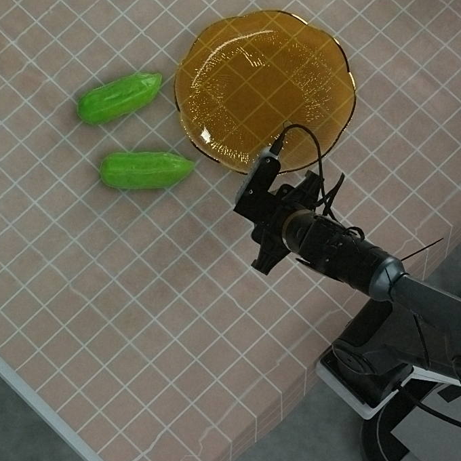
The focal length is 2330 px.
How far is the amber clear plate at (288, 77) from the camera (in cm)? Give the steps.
True size ~ 24.4 cm
Opposite edges: (177, 109), (349, 70)
Apparent size = sqrt((349 - 177)**2 + (109 - 70)**2) = 176 px
Depth = focal length * true size / apparent size = 2330 * 24.4 / 176 = 323.0 cm
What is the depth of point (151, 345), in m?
3.12
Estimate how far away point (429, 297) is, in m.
2.75
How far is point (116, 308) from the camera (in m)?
3.15
